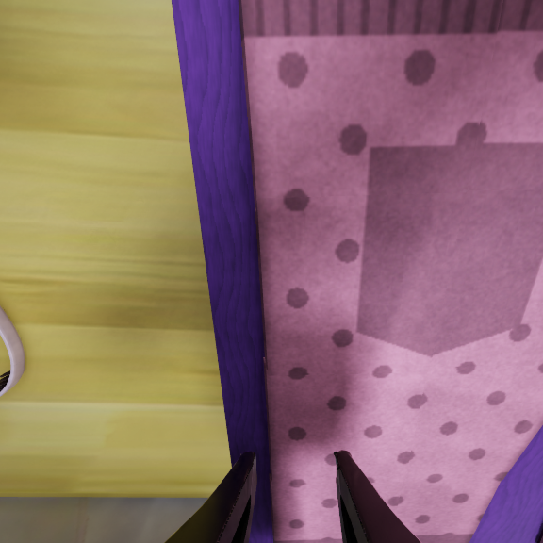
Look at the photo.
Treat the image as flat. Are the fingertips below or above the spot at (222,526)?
Above.
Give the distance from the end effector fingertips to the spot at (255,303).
2.6in.
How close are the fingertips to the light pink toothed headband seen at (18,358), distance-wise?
10.2in.
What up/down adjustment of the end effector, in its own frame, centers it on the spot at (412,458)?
Down: 0.8in.
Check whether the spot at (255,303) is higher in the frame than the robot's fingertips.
Yes.
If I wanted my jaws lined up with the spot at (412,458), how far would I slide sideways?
Right: 2.3in.
